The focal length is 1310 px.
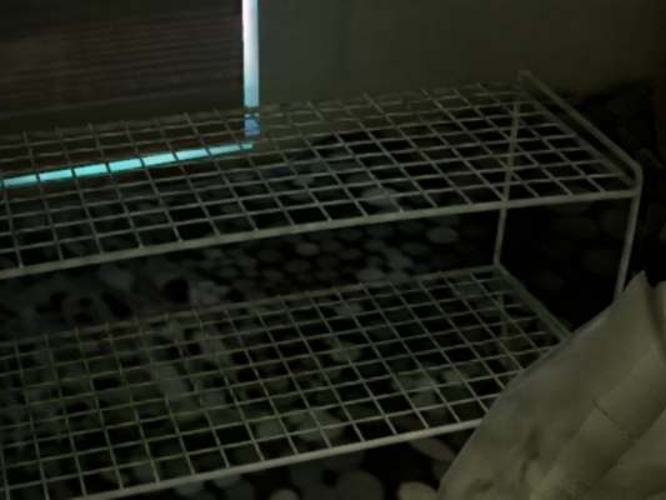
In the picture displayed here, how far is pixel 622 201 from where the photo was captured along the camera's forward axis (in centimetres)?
174.1

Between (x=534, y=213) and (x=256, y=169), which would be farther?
(x=534, y=213)

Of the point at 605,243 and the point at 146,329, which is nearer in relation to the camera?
the point at 146,329

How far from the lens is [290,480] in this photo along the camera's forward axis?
48.18 inches

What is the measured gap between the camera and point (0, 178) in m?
1.004

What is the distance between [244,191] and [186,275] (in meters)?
0.249

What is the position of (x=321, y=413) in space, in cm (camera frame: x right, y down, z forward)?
(-1.1, 16.6, 133.5)

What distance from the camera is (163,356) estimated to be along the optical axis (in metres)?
1.405

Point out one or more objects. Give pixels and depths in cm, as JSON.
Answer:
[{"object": "white wire shelf rack", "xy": [409, 436], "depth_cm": 103.5}]

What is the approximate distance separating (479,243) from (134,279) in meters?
0.426

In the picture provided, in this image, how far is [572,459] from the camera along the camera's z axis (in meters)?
0.750

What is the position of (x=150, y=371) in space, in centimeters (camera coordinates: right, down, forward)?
(-19.2, 12.8, 137.7)

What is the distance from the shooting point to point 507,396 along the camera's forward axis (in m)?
0.824

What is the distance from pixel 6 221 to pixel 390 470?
0.701 m

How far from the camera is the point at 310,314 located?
149.5 cm

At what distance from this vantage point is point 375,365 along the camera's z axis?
1.407 m

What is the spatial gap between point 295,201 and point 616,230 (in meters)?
0.421

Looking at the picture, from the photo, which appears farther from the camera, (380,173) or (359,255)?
(380,173)
